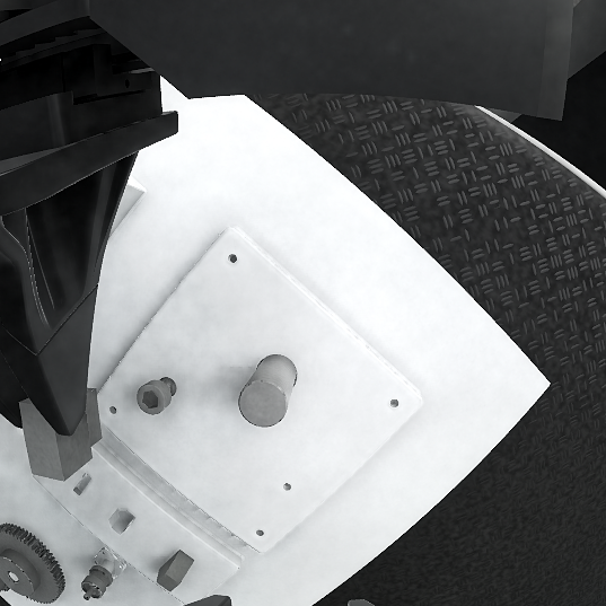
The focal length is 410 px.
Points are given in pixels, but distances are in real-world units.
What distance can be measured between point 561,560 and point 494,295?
0.589 feet

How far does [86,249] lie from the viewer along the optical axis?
8.0 centimetres

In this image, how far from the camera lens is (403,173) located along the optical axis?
17.5cm

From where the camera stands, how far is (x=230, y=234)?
16.4 cm

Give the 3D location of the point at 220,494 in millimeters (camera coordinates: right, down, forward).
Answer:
(-39, 88, 172)

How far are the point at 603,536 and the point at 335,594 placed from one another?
0.579 feet

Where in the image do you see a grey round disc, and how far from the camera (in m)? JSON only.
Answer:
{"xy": [31, 569], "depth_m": 0.179}

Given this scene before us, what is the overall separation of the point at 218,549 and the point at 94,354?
0.115m

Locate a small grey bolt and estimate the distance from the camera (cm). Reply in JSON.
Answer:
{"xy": [159, 397], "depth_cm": 15.1}

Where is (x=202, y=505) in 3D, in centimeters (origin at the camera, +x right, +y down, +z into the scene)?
(-4.9, 9.5, 17.3)

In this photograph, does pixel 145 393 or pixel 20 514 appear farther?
pixel 20 514

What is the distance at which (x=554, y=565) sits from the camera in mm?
184

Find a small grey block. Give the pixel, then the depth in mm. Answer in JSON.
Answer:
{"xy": [179, 560], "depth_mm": 170}

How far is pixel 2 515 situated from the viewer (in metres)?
0.192

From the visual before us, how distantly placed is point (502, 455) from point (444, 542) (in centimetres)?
5.8

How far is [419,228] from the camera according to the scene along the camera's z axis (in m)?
0.176

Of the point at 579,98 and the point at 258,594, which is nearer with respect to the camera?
the point at 258,594

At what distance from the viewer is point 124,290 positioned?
177mm

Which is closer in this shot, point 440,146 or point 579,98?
point 440,146

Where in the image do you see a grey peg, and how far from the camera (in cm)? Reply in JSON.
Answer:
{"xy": [265, 392], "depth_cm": 12.6}

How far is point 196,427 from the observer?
0.558 ft
